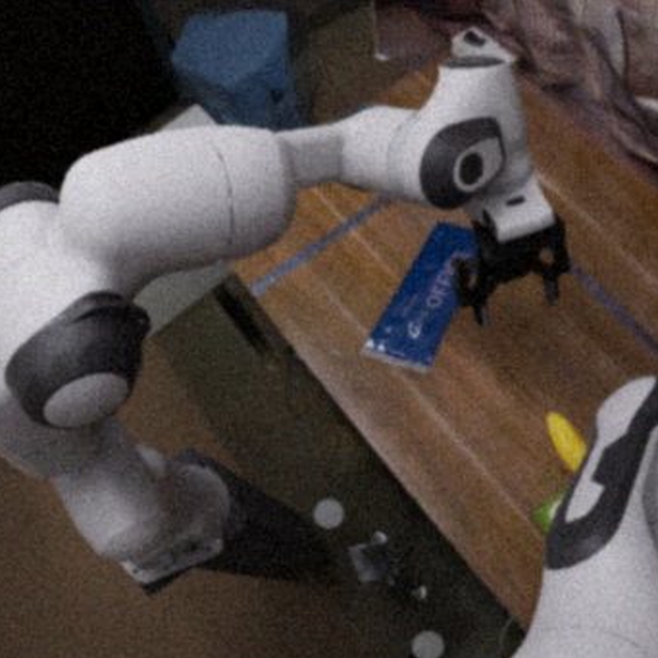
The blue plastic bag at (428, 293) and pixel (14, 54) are 1.66m apart.
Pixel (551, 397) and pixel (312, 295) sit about 0.45m from each other.
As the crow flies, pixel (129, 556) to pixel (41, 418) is 0.32m.
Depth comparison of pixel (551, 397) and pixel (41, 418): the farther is pixel (551, 397).
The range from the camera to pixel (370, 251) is 1.21m.
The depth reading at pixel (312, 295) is 1.20m.
